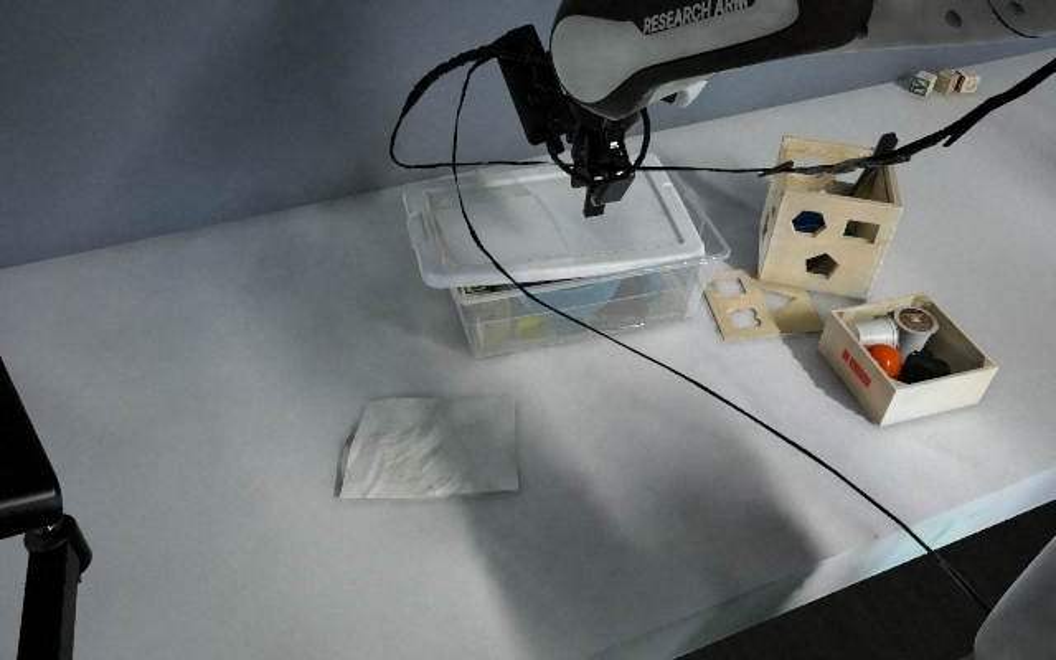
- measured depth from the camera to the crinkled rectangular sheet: 92.2 cm.
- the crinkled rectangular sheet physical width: 18.2 cm.
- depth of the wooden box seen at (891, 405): 92.3 cm.
